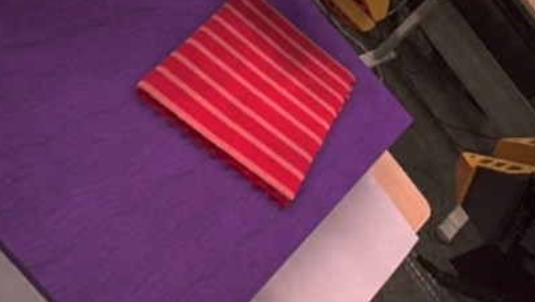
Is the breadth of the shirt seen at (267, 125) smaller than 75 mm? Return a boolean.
false
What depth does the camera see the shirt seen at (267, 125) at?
approximately 451 mm
